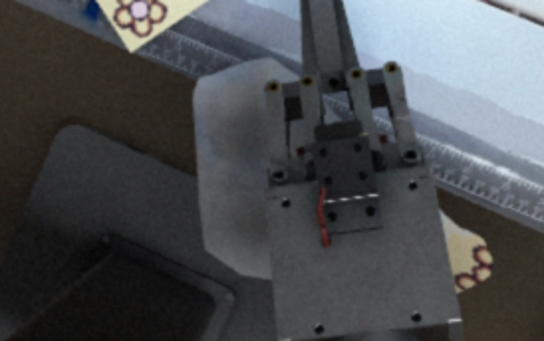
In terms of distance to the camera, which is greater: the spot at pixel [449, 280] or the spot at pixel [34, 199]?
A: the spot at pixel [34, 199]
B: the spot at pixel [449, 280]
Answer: A
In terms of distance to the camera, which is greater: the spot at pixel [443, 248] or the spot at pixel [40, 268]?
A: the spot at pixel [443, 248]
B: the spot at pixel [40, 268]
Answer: B
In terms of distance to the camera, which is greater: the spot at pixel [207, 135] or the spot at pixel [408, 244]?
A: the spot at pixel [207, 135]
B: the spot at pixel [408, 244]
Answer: A
